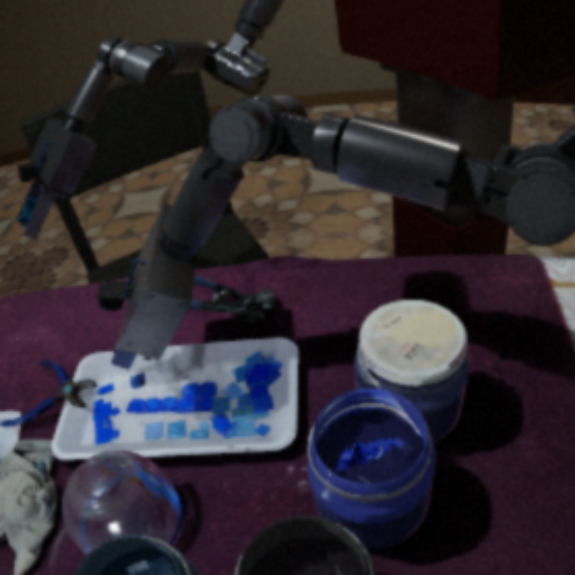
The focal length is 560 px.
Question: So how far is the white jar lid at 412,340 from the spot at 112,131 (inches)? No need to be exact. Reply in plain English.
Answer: My estimate is 42in.

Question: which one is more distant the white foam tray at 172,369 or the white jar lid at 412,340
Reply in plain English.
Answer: The white foam tray is further.

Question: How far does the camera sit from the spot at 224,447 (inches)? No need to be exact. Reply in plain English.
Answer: The camera is 21in from the spot at 224,447.

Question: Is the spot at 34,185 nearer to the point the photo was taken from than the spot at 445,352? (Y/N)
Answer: N

